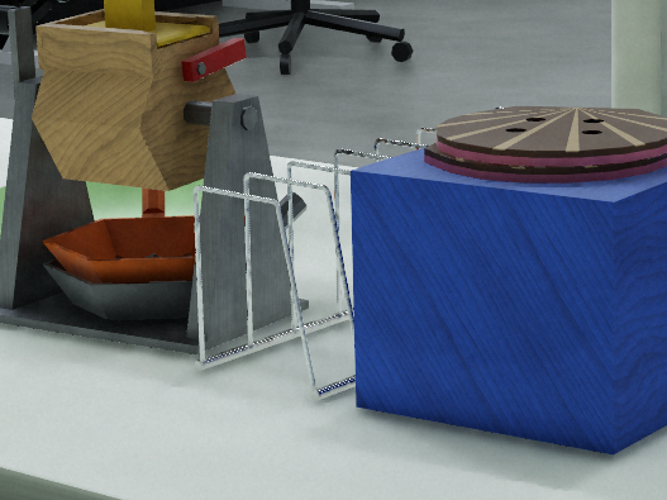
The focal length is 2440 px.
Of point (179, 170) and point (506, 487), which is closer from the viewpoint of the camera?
point (506, 487)

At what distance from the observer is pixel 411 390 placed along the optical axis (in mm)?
1138

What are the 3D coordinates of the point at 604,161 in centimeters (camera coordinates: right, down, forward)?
(12.2, -4.0, 109.5)

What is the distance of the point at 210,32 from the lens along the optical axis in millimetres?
1300

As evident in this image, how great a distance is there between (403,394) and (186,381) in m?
0.128

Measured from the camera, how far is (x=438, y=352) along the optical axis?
112.5 centimetres

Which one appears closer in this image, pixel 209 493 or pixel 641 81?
pixel 209 493

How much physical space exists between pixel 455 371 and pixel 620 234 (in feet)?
0.364

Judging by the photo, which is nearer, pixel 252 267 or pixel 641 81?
pixel 252 267

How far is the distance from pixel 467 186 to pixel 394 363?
0.099 m

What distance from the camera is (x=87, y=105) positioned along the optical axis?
4.187 ft

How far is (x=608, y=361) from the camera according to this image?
107.1cm

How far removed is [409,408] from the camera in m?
1.141

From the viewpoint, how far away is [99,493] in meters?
1.057

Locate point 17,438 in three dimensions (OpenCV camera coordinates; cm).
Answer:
(-14.6, 8.7, 113.2)

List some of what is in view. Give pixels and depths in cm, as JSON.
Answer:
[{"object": "striped brown disc", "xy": [511, 137], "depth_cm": 112.5}, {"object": "silver wire plate shelf", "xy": [290, 263], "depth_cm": 116.4}, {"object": "pan", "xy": [109, 303], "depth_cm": 129.5}, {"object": "wooden container", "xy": [172, 108], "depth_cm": 127.7}, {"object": "chest", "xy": [499, 352], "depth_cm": 110.5}]

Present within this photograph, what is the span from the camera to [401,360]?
1.138 meters

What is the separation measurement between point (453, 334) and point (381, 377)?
0.160ft
